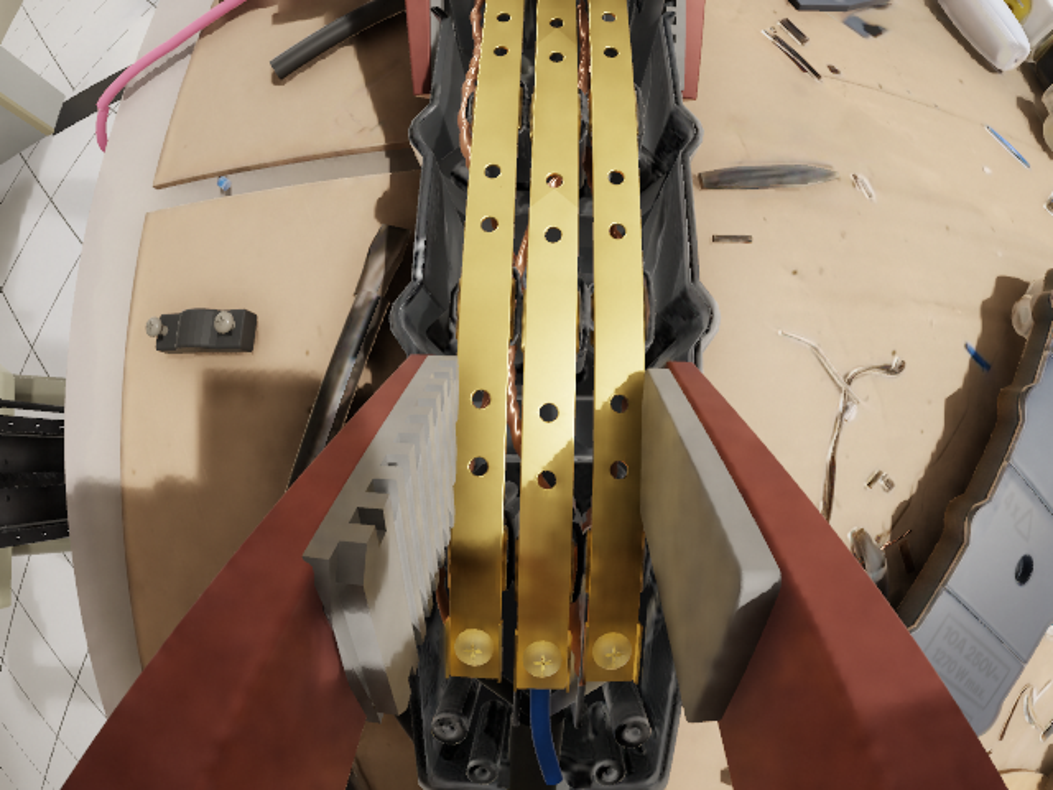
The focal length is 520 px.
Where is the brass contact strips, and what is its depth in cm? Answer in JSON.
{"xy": [607, 654], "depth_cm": 6.3}
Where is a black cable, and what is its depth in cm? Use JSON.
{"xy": [346, 22], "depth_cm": 11.5}
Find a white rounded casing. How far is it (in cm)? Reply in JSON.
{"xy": [979, 27], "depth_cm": 10.6}
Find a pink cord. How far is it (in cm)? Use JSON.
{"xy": [101, 135], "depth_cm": 13.2}
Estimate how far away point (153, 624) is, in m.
0.11
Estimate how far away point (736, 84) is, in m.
0.12
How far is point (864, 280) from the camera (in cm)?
11.1
